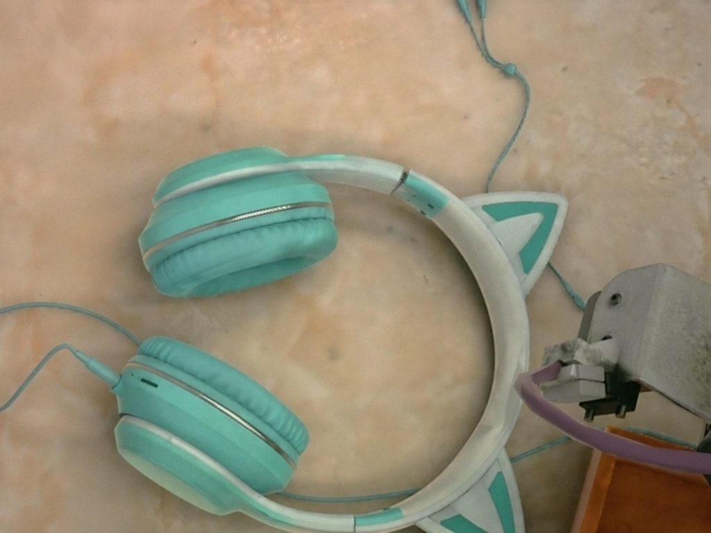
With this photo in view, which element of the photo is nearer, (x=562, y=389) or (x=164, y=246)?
(x=562, y=389)

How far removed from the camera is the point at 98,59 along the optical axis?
1081mm

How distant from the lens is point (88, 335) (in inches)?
41.36

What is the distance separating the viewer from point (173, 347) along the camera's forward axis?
977 mm

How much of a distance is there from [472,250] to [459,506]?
0.120m

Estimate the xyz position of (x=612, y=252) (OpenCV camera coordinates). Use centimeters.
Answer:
(12.3, -0.7, 106.3)

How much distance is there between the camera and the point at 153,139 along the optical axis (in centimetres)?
107.2

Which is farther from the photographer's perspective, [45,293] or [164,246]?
[45,293]

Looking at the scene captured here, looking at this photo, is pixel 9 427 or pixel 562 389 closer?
pixel 562 389

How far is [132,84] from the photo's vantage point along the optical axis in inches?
42.46

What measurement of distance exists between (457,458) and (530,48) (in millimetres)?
210

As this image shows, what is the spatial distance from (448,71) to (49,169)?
199 mm

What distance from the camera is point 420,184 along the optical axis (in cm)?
102.6

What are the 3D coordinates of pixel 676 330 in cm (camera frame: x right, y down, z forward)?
(13.3, 2.6, 91.9)

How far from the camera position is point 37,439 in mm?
1039

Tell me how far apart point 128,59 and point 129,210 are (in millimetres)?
76

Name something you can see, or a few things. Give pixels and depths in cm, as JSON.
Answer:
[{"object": "light blue headphone cable", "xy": [513, 70], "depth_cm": 107.8}]

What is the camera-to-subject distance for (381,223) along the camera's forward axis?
106.4 cm
